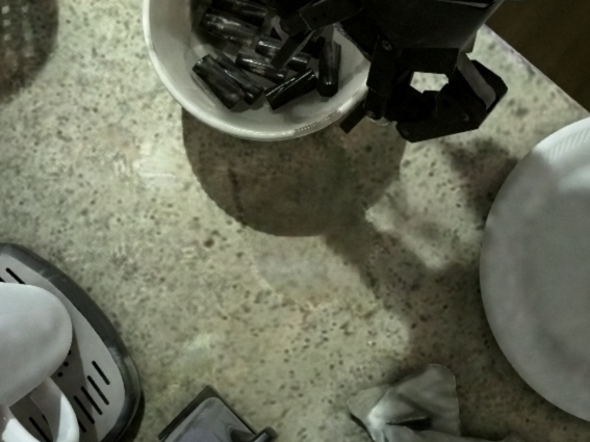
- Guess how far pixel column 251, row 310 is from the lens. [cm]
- 53.6 cm
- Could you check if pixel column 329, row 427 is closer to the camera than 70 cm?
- yes
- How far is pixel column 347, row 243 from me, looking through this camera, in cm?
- 53.7 cm
